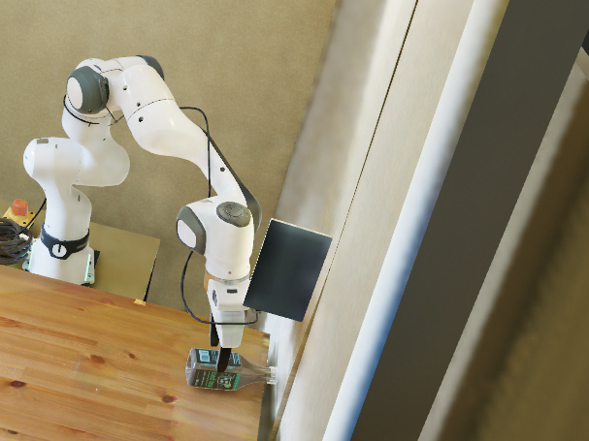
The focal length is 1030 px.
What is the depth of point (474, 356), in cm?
100.9
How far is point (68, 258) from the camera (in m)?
2.56
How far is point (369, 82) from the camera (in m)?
1.97
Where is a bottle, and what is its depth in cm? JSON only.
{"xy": [197, 369], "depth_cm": 209.5}
